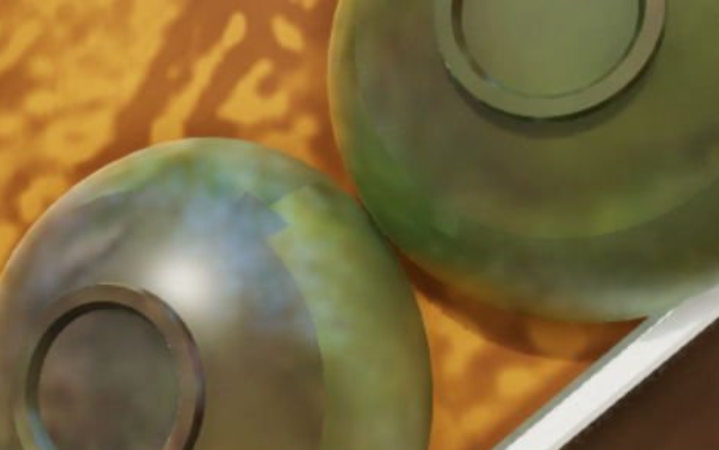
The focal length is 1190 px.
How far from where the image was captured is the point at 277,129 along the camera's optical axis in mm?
202

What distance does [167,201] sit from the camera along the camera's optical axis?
0.183 meters

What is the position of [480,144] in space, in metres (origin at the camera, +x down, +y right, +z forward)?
(-0.011, 0.016, 0.165)

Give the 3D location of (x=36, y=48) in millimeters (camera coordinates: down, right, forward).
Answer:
(-33, -61, 218)

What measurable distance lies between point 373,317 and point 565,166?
0.129ft

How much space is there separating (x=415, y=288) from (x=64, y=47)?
8.0 cm

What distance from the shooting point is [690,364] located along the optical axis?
209 mm

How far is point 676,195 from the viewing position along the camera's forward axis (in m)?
0.163

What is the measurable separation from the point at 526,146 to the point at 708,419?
2.80 inches

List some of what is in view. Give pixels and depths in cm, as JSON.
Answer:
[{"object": "green tea cup", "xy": [622, 65], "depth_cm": 15.6}]

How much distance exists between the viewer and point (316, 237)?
0.184 meters

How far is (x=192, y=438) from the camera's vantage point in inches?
6.66

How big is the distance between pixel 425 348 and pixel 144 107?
0.216 feet

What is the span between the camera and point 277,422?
0.172 metres

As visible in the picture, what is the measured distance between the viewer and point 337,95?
186mm
